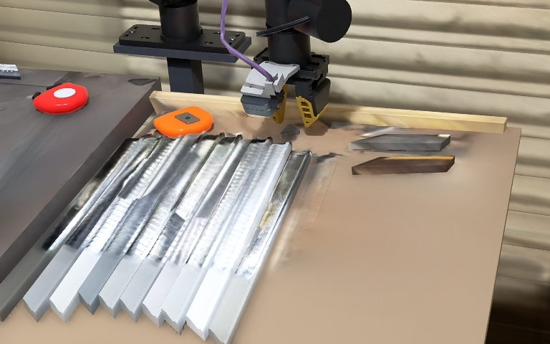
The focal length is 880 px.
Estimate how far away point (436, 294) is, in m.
0.92
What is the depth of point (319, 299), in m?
0.92
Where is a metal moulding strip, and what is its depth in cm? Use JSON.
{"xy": [120, 212], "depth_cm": 106.5}
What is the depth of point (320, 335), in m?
0.87
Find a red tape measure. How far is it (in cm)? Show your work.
Position in the image: (54, 99)
Opposite edges: (33, 102), (87, 94)
Apparent span = sqrt((87 - 33)^2 + (102 - 94)^2) = 55 px
Actual span: about 7.7 cm
Depth = focal length * actual span / apparent span = 880 * 7.7 / 55 = 123.2 cm
